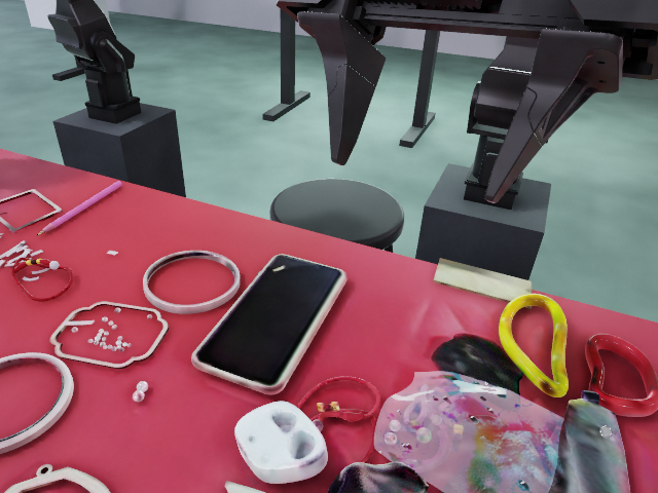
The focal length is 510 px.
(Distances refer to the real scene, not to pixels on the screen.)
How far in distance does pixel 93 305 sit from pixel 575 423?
39.7 centimetres

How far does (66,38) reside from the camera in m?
0.750

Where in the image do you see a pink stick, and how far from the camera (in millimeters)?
(46, 229), 544 millimeters

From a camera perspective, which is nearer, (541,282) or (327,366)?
(327,366)

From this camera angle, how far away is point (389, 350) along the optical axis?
0.426 m

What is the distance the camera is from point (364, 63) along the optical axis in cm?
28.5

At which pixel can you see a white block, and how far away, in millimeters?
(285, 444), 323 millimeters

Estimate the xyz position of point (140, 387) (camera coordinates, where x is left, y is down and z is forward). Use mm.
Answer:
(138, 104, 371)

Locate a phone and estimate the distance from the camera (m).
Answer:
(287, 286), 0.472 m

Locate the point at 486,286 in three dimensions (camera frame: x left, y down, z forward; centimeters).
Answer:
(-15.2, 3.8, 50.0)

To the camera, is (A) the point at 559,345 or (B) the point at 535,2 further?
(A) the point at 559,345

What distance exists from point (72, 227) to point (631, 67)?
53.3cm

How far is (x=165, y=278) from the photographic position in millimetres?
490

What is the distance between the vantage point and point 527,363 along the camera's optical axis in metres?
0.404

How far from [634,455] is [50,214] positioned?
595 millimetres

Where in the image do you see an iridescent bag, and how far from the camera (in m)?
[475, 449], 0.337 m

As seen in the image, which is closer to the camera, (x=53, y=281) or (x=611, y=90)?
(x=611, y=90)

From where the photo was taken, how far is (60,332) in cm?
42.1

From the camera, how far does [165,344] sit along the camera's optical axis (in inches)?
16.46

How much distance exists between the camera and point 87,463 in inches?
12.86

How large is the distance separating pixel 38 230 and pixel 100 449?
0.311m
